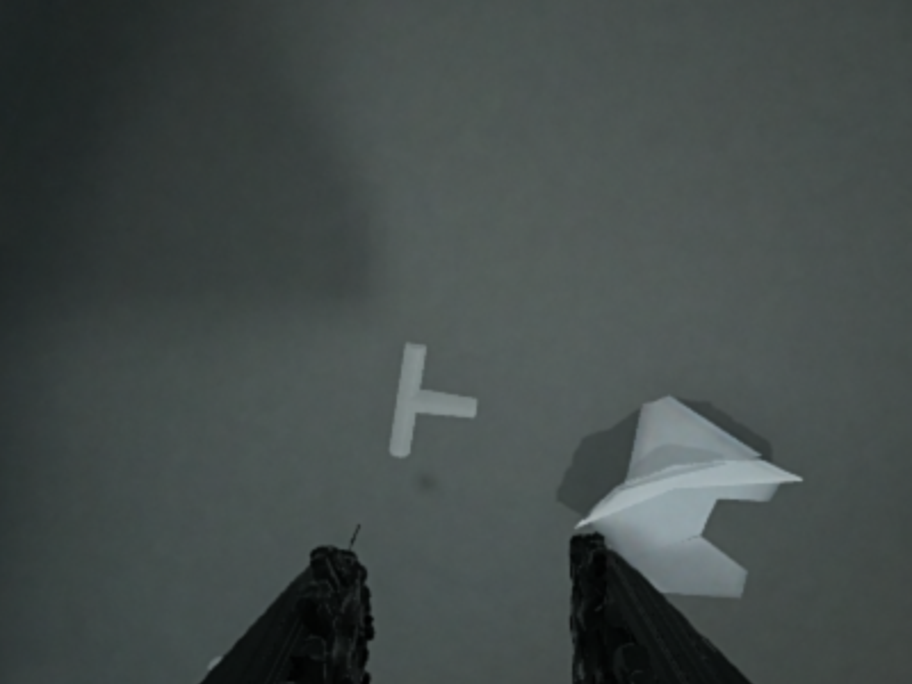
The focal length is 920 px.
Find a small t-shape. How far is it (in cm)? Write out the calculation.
Location: (422, 402)
Endpoints: (397, 398), (476, 411)
Span in the image = √((476 - 397)² + (411 - 398)²) = 80 px
Real span ≈ 1.2 cm
Distance = focal length × real span / span in the image = 920 × 1.2 / 80 = 13.8 cm
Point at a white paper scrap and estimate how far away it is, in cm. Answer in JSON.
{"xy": [641, 507], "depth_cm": 15.0}
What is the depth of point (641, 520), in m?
0.15
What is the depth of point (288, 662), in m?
0.07
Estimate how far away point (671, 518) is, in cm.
15.2
